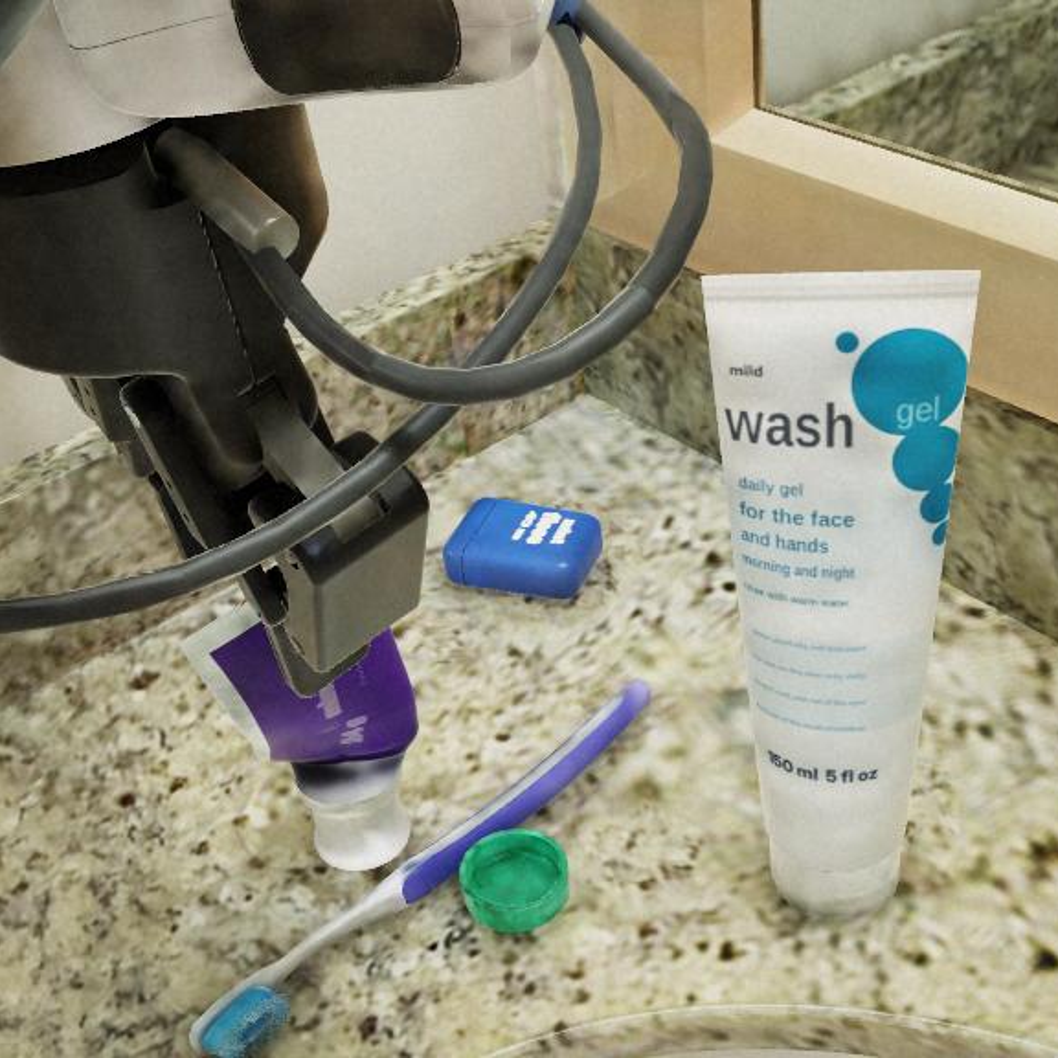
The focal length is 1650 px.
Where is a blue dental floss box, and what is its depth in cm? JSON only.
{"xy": [550, 539], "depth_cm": 59.5}
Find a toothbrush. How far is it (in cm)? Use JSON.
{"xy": [226, 1020], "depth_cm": 44.8}
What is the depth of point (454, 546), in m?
0.599
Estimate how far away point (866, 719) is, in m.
0.418
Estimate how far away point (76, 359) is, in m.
0.291
